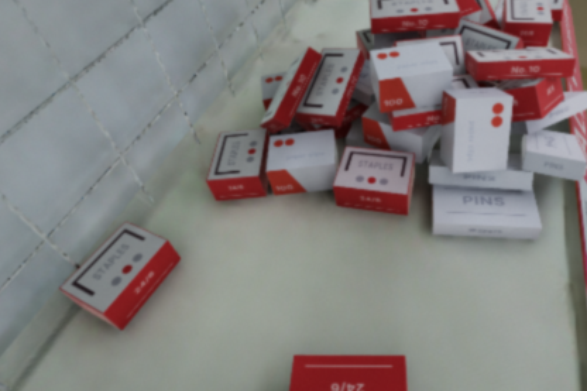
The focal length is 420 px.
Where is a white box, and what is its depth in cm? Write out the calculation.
Location: (490, 115)
Edge pixels: (474, 171), (478, 87)
Apparent size = √((478 - 474)² + (171 - 87)²) = 84 px
Physical size ≈ 5.6 cm
Depth = focal length × physical size / apparent size = 420 × 5.6 / 84 = 28.0 cm
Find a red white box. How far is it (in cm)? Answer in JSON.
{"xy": [326, 381], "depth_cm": 18.7}
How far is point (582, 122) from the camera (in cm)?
36.3
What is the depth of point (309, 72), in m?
0.335
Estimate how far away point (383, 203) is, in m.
0.291
